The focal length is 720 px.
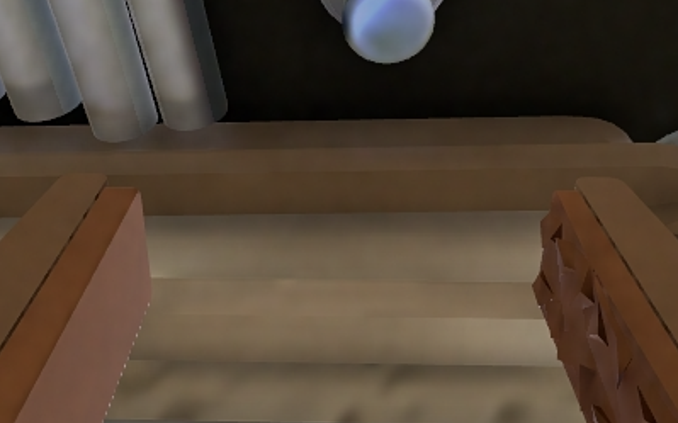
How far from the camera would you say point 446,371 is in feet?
0.402

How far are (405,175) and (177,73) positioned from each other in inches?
2.57

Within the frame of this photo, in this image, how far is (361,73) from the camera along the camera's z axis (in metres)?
0.194

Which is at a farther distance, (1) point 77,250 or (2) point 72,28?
(2) point 72,28

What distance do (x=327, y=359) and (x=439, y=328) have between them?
19 millimetres

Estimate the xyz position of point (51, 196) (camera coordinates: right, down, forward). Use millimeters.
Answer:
(-25, -1, 62)

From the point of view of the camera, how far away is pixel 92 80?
0.577ft

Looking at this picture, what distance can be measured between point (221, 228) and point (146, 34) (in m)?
0.051

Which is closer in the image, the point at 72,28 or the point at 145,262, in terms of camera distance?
the point at 145,262

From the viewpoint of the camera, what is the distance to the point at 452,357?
120mm

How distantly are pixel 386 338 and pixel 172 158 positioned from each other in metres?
0.062

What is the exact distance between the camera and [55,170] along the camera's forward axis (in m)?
0.149

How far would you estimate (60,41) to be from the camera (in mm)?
179

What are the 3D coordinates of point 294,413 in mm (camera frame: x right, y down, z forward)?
(-7, 31, 114)

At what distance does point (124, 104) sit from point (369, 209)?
0.072 metres

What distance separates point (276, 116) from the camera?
0.203 meters

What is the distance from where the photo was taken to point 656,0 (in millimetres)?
180

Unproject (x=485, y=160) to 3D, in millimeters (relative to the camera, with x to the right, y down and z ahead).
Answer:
(30, -11, 147)

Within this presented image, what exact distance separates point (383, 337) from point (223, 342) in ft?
0.084

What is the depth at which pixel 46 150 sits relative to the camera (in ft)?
0.610
